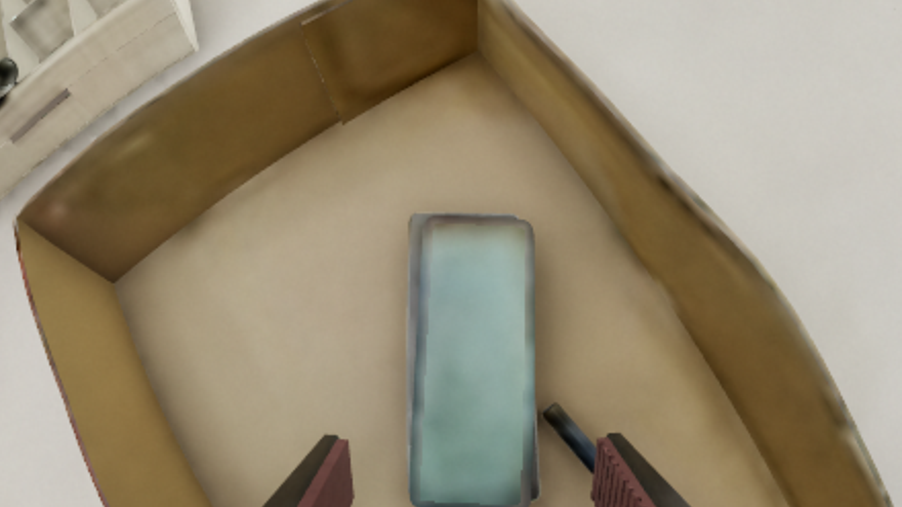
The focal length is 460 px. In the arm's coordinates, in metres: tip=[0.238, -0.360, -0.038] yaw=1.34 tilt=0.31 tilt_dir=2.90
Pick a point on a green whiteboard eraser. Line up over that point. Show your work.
Green whiteboard eraser: pixel (490, 401)
Where the gripper would land: (471, 448)
Gap right in the image ≈ 0.007 m
Gap up in the image ≈ 0.016 m
Image right, in the arm's axes = (cos(yaw), sin(yaw)) = (cos(1.34), sin(1.34)) = (0.229, 0.973)
Image up, in the arm's axes = (-sin(yaw), cos(yaw)) = (-0.973, 0.229)
Move = gap right × image right + gap up × image up = 0.007 × (0.229, 0.973) + 0.016 × (-0.973, 0.229) = (-0.014, 0.010) m
Target = tip + move = (0.238, -0.360) + (-0.014, 0.010) = (0.224, -0.350) m
Length of the move = √((-0.014)² + 0.010²) = 0.017 m
Lined up before moving (within 0.02 m)? 0.017 < 0.02, so yes
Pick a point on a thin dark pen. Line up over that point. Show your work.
Thin dark pen: pixel (581, 444)
Where the gripper would land: (471, 448)
Gap right in the image ≈ 0.043 m
Gap up in the image ≈ -0.004 m
Image right, in the arm's axes = (cos(yaw), sin(yaw)) = (cos(1.34), sin(1.34)) = (0.229, 0.973)
Image up, in the arm's axes = (-sin(yaw), cos(yaw)) = (-0.973, 0.229)
Move = gap right × image right + gap up × image up = 0.043 × (0.229, 0.973) + (-0.004) × (-0.973, 0.229) = (0.014, 0.041) m
Target = tip + move = (0.238, -0.360) + (0.014, 0.041) = (0.252, -0.319) m
Length of the move = √(0.014² + 0.041²) = 0.043 m
Lined up before moving (within 0.02 m)? 0.043 ≥ 0.02, so no
